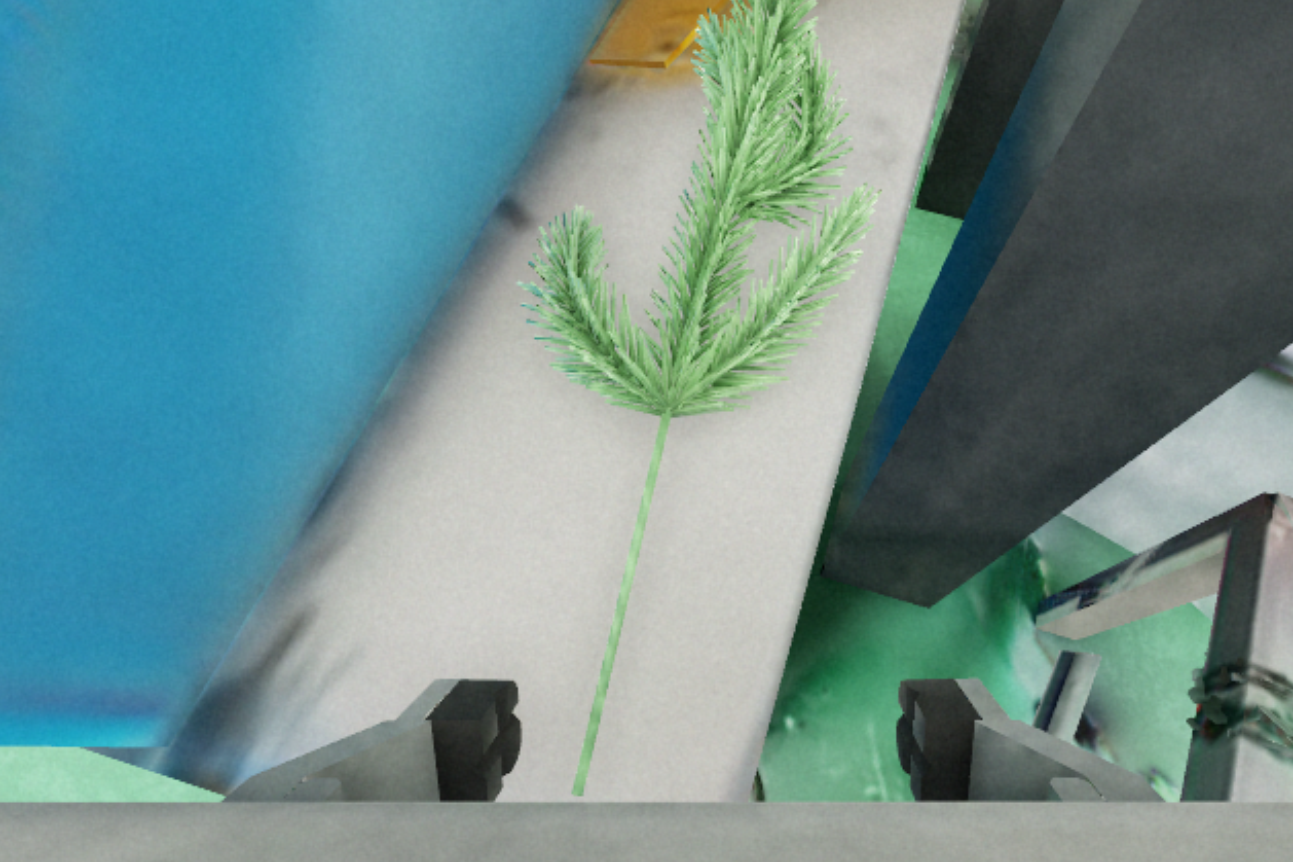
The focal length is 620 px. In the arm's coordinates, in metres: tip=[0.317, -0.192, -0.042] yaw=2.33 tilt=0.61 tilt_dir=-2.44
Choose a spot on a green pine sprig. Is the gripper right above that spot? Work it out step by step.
Green pine sprig: at (747, 108)
Going straight down, the gripper lands at: (709, 716)
Error right in the picture ≈ 0.008 m
Error up in the picture ≈ 0.170 m
Picture right, in the arm's axes = (cos(yaw), sin(yaw)) = (cos(2.33), sin(2.33)) = (-0.688, 0.725)
Picture up, in the arm's axes = (-sin(yaw), cos(yaw)) = (-0.725, -0.688)
Move = error right * picture right + error up * picture up = 0.008 * (-0.688, 0.725) + 0.170 * (-0.725, -0.688) = (-0.129, -0.111) m
Target = tip + move = (0.317, -0.192) + (-0.129, -0.111) = (0.188, -0.303) m
Length of the move = sqrt((-0.129)^2 + (-0.111)^2) = 0.170 m
Lined up (within 0.02 m)? 0.170 >= 0.02, so no
